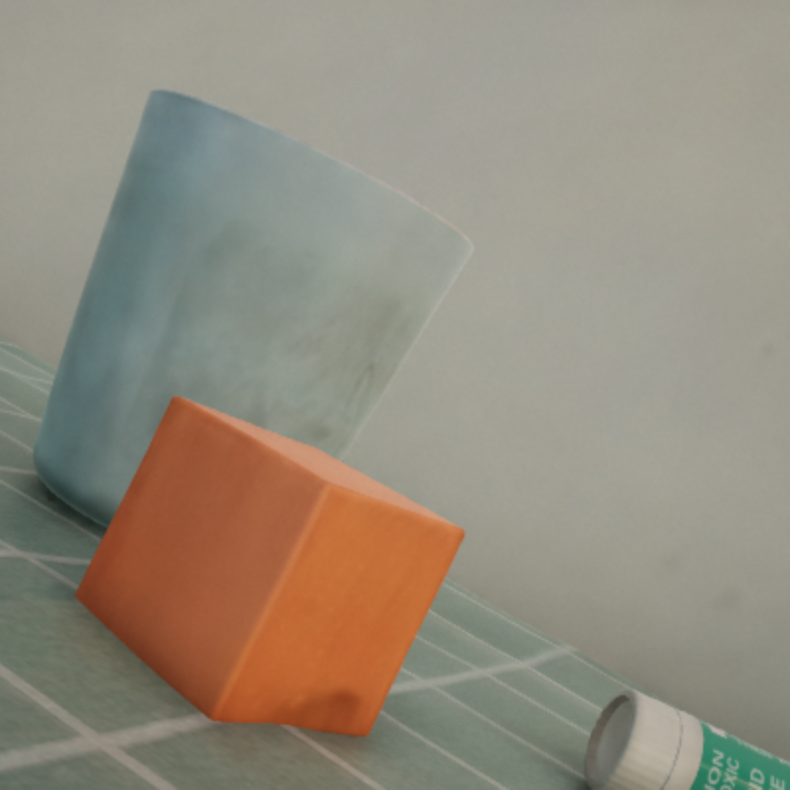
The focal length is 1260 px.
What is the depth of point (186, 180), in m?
0.236
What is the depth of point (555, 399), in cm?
39.4
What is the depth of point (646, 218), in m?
0.391
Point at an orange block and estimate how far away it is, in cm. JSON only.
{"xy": [216, 589], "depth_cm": 17.0}
